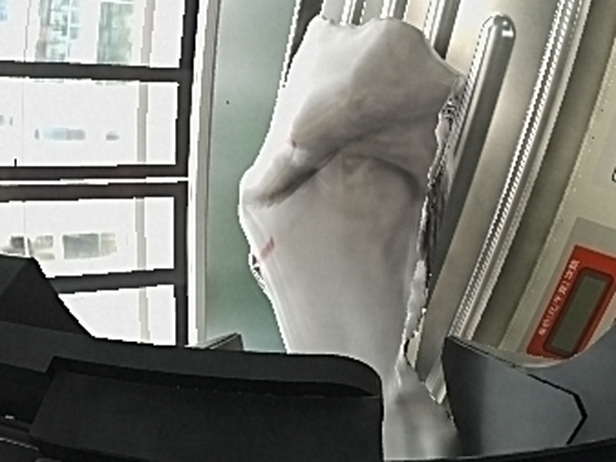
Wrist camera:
Measure the straight-line distance from the small white package seen at (328, 223) to the point at (293, 194). Report lengths in centimetres. 4 centimeters
what's the gap in depth from the point at (565, 437) to the point at (304, 170)
Report lengths in centimetres. 19 centimeters
Is the small white package seen at (328, 223) nearer than 14 centimeters to the camera or not? No
I want the one farther from the camera, the point at (591, 190) or the point at (315, 72). The point at (315, 72)
Depth to the point at (293, 194), please. Report lengths in centimetres. 26 centimeters
